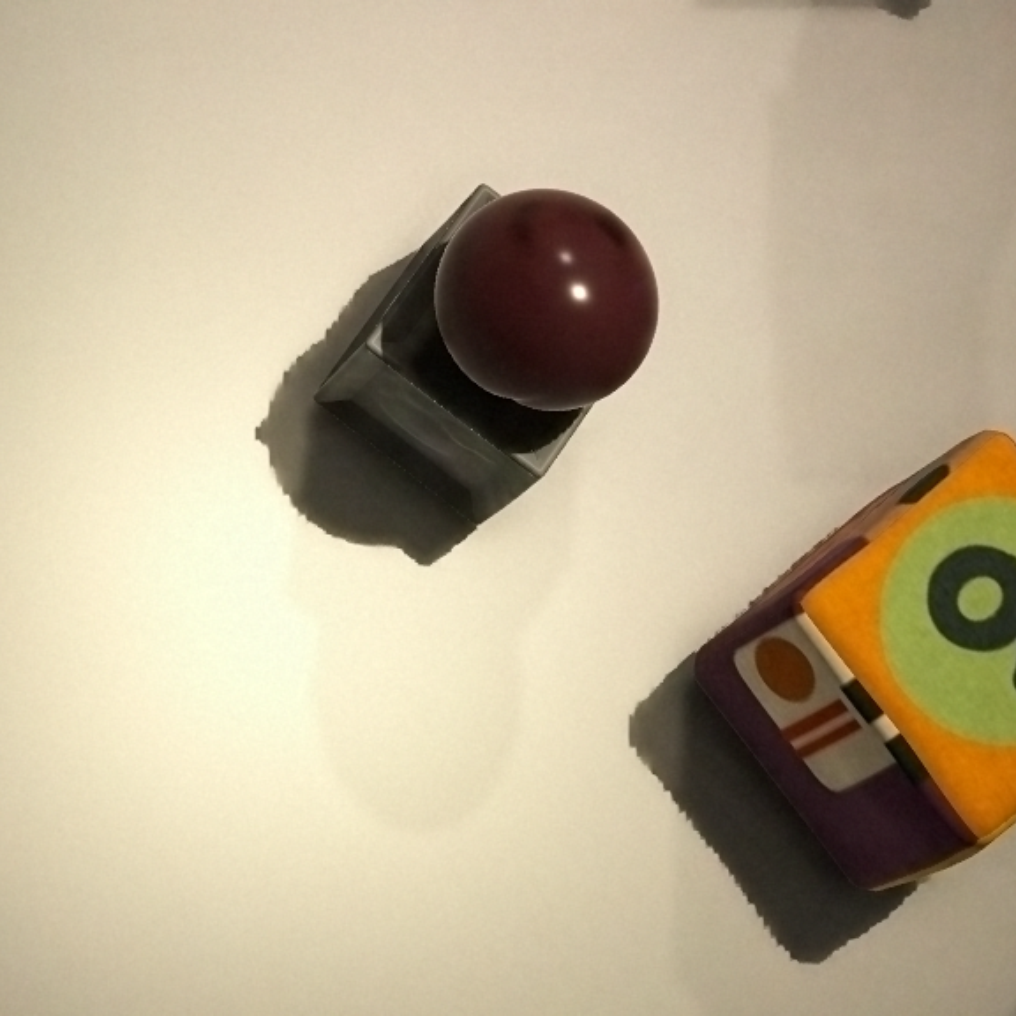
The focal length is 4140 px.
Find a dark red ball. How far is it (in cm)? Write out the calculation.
Location: (554, 307)
Opposite edges: (467, 220), (627, 380)
Apparent size = sqrt((627 - 467)^2 + (380 - 220)^2) = 226 px
Actual size ≈ 5.3 cm
Distance = focal length * actual size / apparent size = 4140 * 5.3 / 226 = 97.1 cm
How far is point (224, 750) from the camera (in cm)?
101.9
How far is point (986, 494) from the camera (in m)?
1.01
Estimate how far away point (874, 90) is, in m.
1.11
